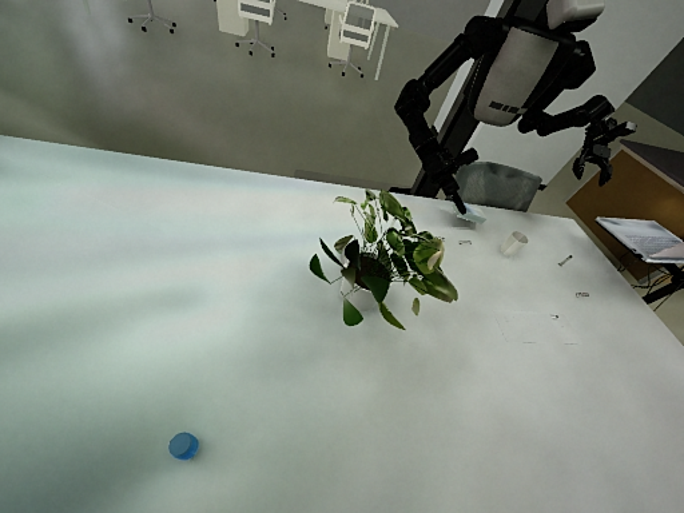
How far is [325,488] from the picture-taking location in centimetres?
52.0

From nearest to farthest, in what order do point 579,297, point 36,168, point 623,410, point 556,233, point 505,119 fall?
1. point 623,410
2. point 36,168
3. point 579,297
4. point 505,119
5. point 556,233

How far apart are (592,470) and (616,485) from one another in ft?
0.18

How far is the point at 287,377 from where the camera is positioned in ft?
2.07

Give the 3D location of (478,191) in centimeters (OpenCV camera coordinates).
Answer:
(64.2, -30.4, 127.9)

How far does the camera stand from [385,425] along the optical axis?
0.61m

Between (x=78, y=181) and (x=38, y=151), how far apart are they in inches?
8.40

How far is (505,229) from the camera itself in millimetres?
1210

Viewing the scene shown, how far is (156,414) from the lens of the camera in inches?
21.15

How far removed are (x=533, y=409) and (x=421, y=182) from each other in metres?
1.32

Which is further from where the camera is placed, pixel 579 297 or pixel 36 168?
pixel 579 297

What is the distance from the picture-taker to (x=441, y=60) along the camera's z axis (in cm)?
105.1

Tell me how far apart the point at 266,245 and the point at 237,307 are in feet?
0.76

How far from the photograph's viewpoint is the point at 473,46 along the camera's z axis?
3.222 feet

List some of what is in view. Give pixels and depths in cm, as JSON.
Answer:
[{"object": "potted green plant", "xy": [362, 295], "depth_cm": 70.3}, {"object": "laptop", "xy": [651, 241], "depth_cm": 110.9}, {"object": "small blue jar", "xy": [181, 449], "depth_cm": 46.1}, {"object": "flat white box", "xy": [472, 214], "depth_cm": 109.0}, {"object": "small white cup", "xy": [517, 238], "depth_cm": 108.3}]

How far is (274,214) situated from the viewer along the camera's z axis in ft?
3.16

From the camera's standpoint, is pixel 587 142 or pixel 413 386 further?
pixel 587 142

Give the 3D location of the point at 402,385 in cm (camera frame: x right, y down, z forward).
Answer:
(15.1, 31.9, 67.6)
